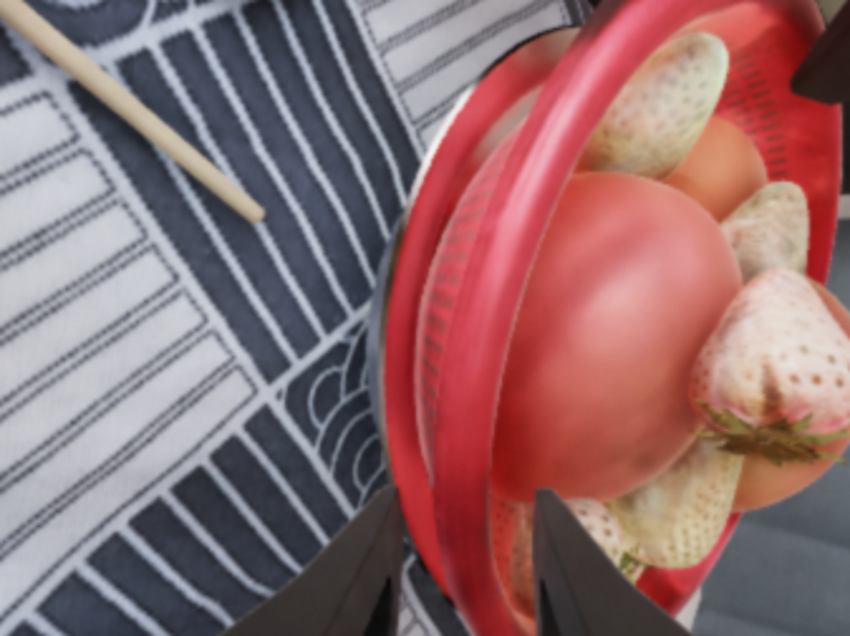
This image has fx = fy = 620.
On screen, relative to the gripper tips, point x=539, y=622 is lower.
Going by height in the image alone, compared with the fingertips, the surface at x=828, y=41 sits higher.
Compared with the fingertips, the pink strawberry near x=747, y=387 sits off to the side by 0.051 meters right.
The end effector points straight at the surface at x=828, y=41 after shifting 0.077 meters right and 0.069 meters up.
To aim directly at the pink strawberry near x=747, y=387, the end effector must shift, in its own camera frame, up.
